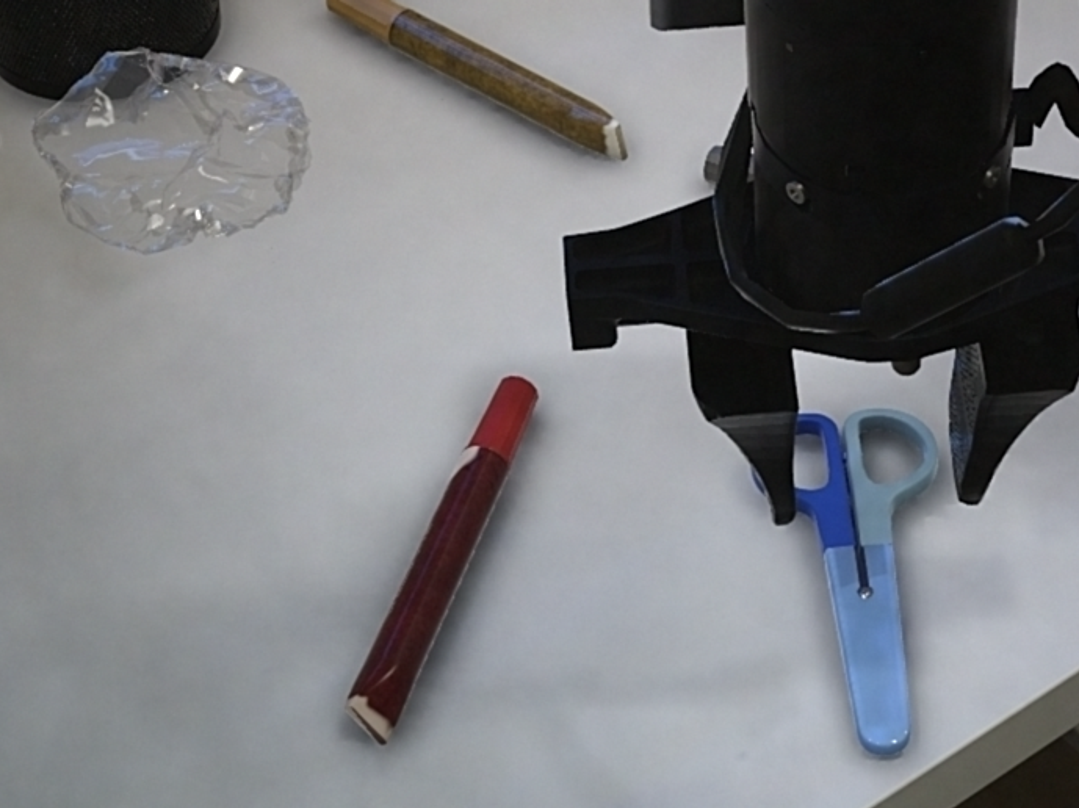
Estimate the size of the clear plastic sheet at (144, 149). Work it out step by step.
True size ≈ 8.2 cm
Edge pixels: (51, 170), (305, 114)
Size in the image = √((305 - 51)² + (170 - 114)²) = 260 px
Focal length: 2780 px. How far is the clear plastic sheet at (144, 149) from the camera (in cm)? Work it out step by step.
Depth = focal length × true size / size in the image = 2780 × 8.2 / 260 = 87.7 cm
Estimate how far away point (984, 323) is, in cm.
62.3
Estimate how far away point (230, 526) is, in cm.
78.1
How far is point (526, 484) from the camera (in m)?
0.791
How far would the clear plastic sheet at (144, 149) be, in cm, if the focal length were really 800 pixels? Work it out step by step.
Depth = focal length × true size / size in the image = 800 × 8.2 / 260 = 25.2 cm
